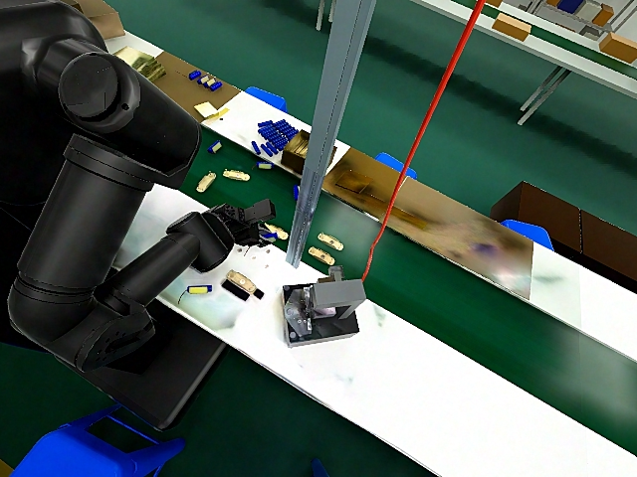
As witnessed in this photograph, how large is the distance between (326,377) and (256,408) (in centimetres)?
73.0

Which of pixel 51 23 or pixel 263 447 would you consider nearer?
pixel 51 23

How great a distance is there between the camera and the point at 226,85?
1325 millimetres

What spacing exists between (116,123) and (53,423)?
1497mm

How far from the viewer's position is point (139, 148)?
333 millimetres

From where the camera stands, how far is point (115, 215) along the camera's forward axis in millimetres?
327

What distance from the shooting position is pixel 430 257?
1038mm

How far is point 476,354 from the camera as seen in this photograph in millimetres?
876

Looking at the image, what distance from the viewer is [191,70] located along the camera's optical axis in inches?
52.71

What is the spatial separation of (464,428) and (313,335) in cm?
49.3

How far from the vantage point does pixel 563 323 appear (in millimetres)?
996

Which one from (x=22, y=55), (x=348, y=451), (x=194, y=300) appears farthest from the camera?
(x=348, y=451)

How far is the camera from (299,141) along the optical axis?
3.897 ft

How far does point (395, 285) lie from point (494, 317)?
1.193 feet

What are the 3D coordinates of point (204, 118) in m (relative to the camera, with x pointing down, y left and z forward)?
(-0.513, 0.488, 1.172)

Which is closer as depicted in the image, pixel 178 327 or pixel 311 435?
pixel 178 327

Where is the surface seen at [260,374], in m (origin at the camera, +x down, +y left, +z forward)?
(0.668, 0.286, 1.347)
